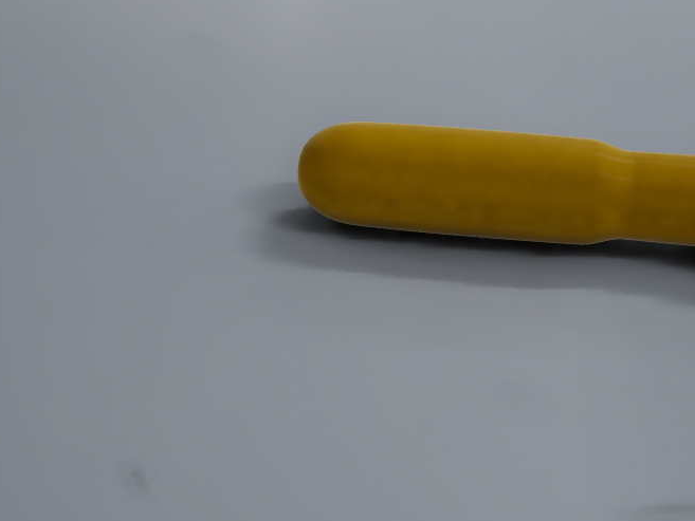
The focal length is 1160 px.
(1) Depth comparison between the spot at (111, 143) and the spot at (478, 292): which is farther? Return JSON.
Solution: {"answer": "spot at (111, 143)"}
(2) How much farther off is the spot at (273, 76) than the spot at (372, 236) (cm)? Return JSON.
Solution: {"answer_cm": 5.5}
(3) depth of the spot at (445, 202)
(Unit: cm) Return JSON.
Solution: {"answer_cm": 19.0}
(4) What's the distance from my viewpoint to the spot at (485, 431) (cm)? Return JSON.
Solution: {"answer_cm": 15.7}
